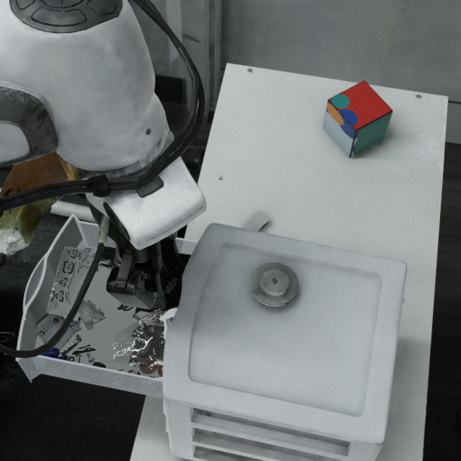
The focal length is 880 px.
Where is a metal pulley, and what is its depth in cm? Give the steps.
Pixel: (281, 291)
Edge pixels: (250, 284), (298, 284)
Size in pixels = 298 - 250 = 48 px
True size ~ 4.4 cm
Depth = focal length * true size / size in pixels = 880 * 4.4 / 48 = 80.7 cm
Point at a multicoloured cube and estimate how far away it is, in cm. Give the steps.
Pixel: (367, 115)
Edge pixels: (333, 139), (380, 97)
Size in pixels = sqrt((380 - 333)**2 + (139 - 97)**2) = 63 px
True size ~ 8.0 cm
Depth = focal length * true size / size in pixels = 880 * 8.0 / 63 = 111.7 cm
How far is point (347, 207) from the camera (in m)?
1.061
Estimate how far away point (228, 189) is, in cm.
107.2
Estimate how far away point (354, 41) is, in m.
2.031
